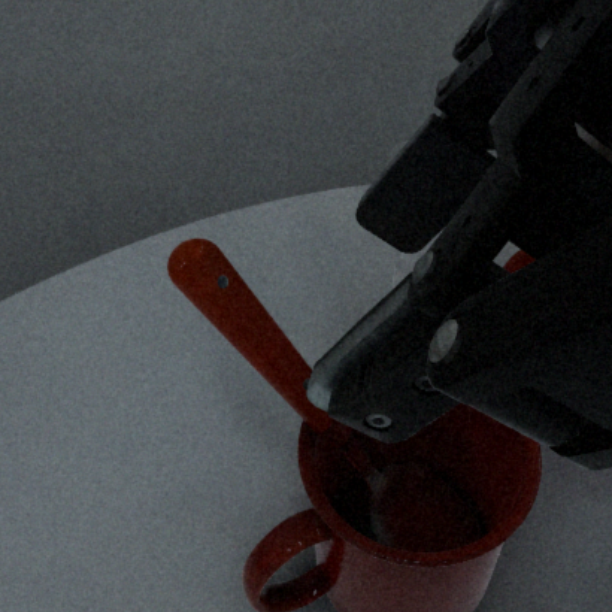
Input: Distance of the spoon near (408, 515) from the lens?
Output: 10.0 inches
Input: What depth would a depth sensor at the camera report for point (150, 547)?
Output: 11.1 inches
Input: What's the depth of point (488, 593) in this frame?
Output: 9.8 inches
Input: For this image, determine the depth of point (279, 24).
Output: 22.2 inches
